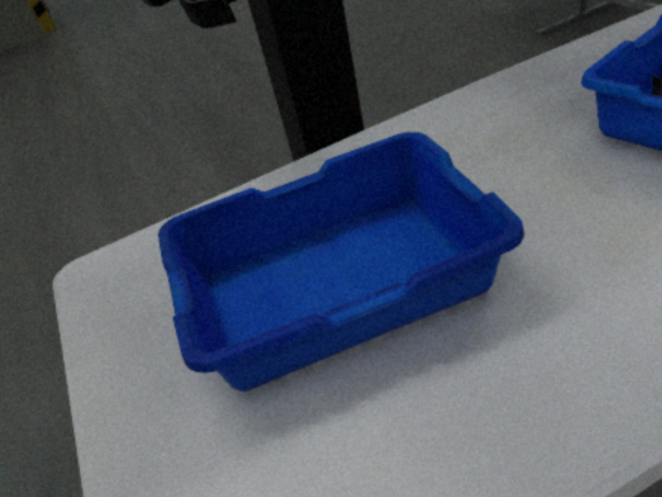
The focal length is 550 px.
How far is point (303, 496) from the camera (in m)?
0.434
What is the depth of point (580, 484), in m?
0.399
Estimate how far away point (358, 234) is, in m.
0.646
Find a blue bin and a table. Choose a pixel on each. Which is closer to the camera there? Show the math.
Blue bin: at (375, 253), depth ≈ 61.6 cm
Table: at (647, 6), depth ≈ 228.9 cm
Comparison: 61.6 < 228.9
Closer to the camera: blue bin
